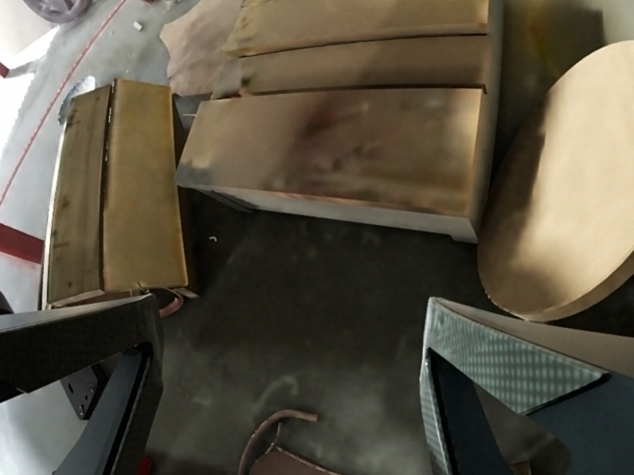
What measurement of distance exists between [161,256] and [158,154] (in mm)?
98

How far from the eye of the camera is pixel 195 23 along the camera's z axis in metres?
0.498

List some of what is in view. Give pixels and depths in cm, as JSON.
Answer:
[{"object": "brown hoop", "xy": [244, 456], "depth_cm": 30.1}, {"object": "wooden disc", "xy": [627, 169], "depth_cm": 13.5}, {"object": "wooden crate", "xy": [326, 116], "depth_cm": 25.1}, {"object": "slatted wooden container", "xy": [95, 231], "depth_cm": 28.8}]

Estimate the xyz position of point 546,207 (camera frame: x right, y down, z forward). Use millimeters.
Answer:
(115, -14, 187)

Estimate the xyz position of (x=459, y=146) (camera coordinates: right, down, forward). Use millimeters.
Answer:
(74, -47, 204)

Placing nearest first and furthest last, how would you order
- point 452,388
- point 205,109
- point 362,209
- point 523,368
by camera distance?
point 523,368, point 452,388, point 362,209, point 205,109

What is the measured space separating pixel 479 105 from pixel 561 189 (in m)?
0.062

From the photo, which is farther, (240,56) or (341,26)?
(240,56)

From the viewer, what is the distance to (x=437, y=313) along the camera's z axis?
3.03 inches

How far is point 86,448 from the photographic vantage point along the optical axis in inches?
2.53

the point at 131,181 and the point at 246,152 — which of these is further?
the point at 131,181

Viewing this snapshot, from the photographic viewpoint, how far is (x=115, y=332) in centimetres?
6.9

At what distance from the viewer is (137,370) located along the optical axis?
0.079 meters

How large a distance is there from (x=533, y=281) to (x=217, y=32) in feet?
1.499

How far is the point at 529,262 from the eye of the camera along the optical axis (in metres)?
0.184

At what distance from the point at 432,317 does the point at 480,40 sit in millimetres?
209

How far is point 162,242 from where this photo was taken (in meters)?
0.315

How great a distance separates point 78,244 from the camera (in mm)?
284
